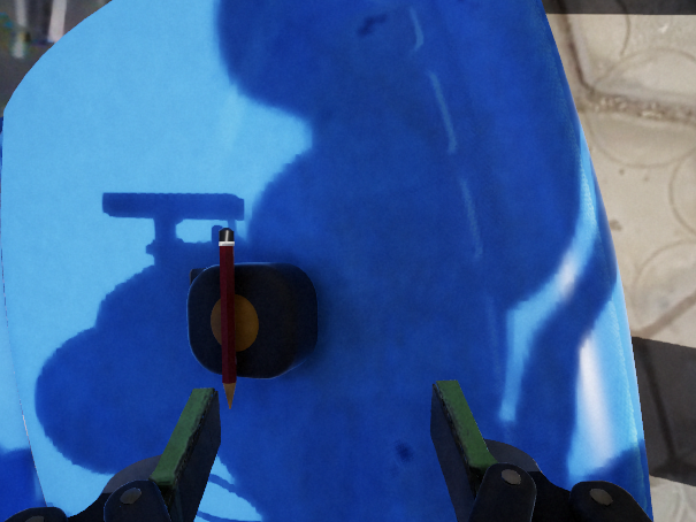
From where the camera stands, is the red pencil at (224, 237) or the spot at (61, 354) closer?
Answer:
The red pencil at (224, 237)
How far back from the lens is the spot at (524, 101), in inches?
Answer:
Around 7.8 in
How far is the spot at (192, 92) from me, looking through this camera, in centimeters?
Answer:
Around 25.1 cm
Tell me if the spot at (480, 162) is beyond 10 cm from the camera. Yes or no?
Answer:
Yes
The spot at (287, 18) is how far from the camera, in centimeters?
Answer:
Around 22.7 cm
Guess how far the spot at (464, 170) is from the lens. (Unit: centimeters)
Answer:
Around 20.6 cm
